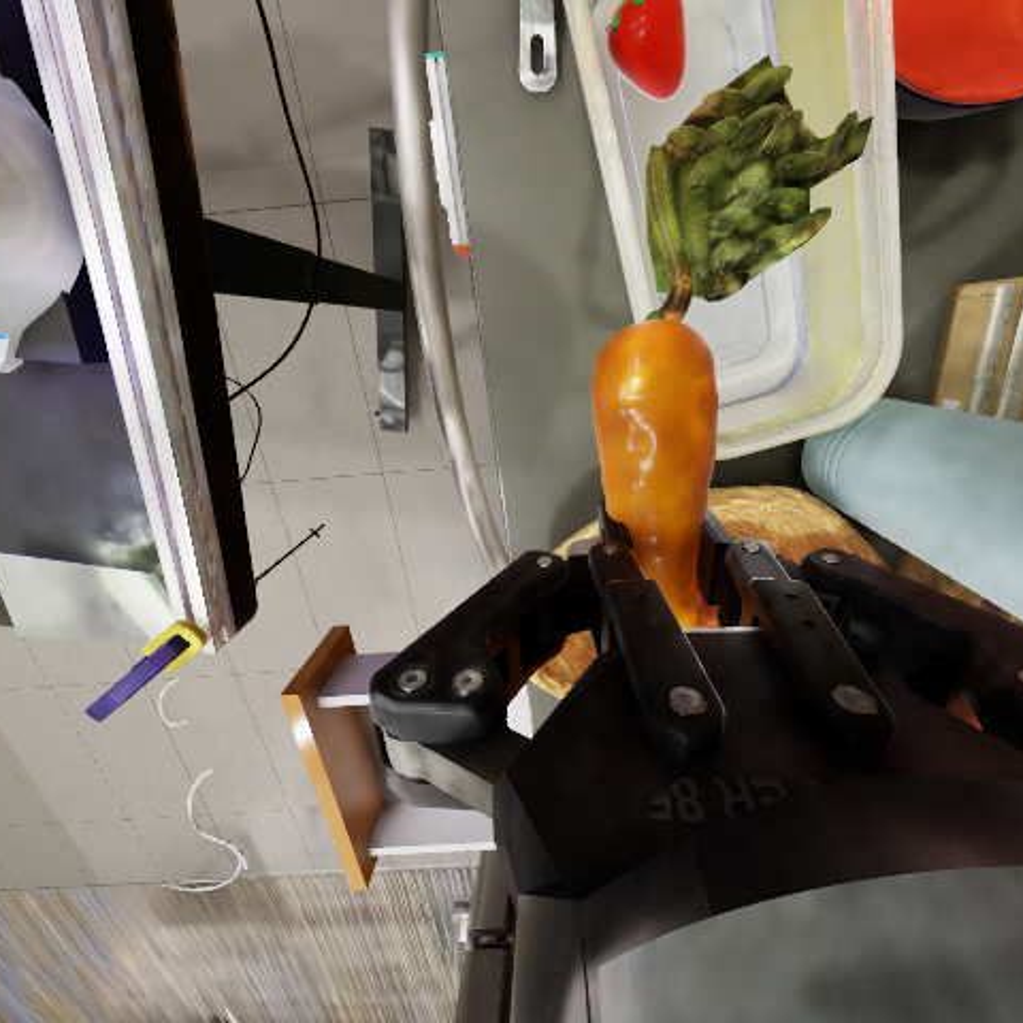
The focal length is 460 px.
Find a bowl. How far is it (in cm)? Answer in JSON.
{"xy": [904, 105], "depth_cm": 21.2}
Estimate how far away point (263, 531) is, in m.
1.260
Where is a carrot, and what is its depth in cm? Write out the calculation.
Location: (747, 148)
Edges: (626, 526), (786, 65)
Size in pixels = √((786 − 626)² + (526 − 65)²) = 488 px
Actual size ≈ 13.7 cm
Distance = focal length × actual size ÷ size in pixels = 460 × 13.7 ÷ 488 = 12.9 cm
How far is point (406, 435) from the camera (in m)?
1.164
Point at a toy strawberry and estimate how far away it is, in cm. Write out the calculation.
Location: (646, 56)
Edges: (607, 51), (685, 51)
Size in pixels = 685 − 607 = 78 px
Actual size ≈ 3.6 cm
Distance = focal length × actual size ÷ size in pixels = 460 × 3.6 ÷ 78 = 21.2 cm
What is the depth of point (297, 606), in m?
1.344
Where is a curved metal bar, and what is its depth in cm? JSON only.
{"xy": [414, 13], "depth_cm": 28.5}
